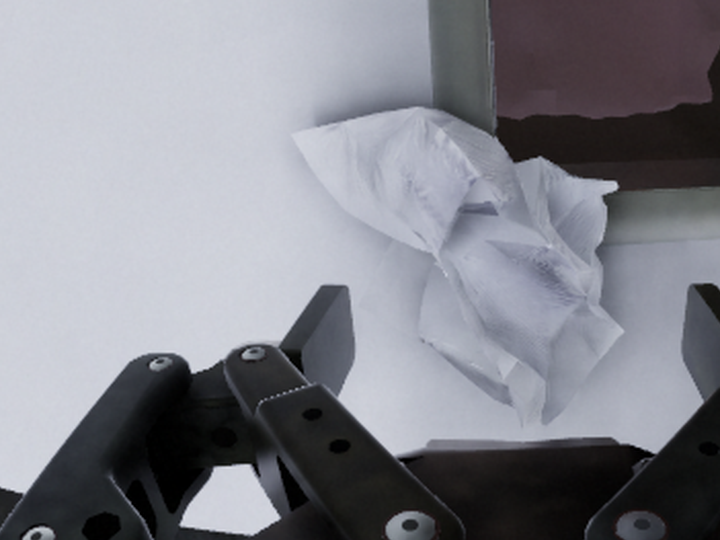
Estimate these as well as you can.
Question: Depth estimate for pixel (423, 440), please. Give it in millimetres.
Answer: about 216 mm

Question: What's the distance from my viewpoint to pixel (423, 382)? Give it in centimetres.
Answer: about 20.6 cm

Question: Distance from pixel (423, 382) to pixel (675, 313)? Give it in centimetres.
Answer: about 9.0 cm

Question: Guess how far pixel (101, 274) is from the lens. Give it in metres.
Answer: about 0.221 m

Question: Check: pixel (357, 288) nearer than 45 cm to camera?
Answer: yep

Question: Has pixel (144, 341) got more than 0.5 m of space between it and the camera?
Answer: nope

